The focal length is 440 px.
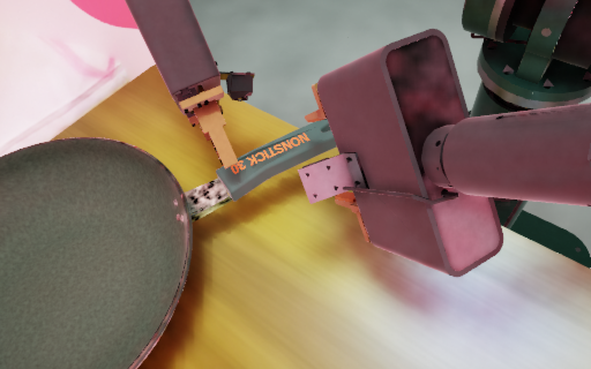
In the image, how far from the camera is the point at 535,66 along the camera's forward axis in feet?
1.409

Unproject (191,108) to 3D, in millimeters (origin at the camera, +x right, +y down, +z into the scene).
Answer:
(-90, -65, 380)

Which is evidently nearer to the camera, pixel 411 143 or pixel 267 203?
pixel 411 143

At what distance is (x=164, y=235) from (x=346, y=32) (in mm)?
1572

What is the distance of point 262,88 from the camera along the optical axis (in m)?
1.695

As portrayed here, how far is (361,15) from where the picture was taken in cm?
189.5

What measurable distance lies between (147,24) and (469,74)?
4.985 ft

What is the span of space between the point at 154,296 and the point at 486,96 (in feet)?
1.401

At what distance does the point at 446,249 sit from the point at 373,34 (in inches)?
67.29

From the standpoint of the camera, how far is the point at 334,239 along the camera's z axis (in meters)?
0.474

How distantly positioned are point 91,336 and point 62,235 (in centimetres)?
13.5

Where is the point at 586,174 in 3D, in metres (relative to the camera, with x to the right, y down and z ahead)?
(0.106, -0.004, 0.160)

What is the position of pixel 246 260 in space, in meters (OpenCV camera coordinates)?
(-0.053, 0.081, 0.470)

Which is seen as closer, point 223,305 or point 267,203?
point 223,305

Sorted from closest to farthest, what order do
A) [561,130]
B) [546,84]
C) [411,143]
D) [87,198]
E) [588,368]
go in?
[561,130] < [411,143] < [588,368] < [546,84] < [87,198]

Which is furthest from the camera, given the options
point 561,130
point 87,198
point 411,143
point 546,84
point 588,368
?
point 87,198

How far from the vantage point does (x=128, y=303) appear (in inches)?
17.69

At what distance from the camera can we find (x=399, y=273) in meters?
0.445

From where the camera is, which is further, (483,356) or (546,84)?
(546,84)

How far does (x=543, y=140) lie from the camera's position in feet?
0.576

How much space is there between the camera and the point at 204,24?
196.3 centimetres

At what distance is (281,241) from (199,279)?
9.5 cm

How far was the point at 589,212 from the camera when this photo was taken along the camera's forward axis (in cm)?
127.0
